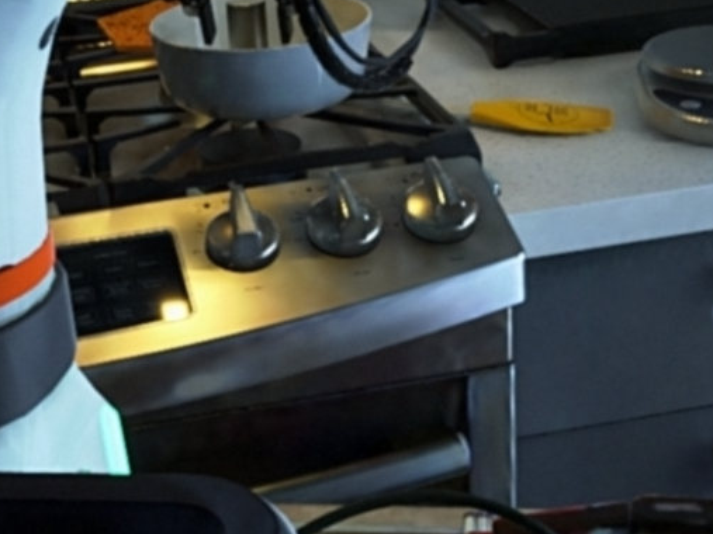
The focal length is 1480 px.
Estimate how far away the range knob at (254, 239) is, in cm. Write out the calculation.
Actual size: about 5.2 cm
Edges: (213, 216), (279, 253)
Apparent size = sqrt((279 - 213)^2 + (253 - 216)^2) = 76 px
Distance = focal length * actual size / apparent size = 1480 * 5.2 / 76 = 101.3 cm
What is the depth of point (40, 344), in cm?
57.9
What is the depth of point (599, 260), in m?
1.117
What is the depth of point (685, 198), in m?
1.083
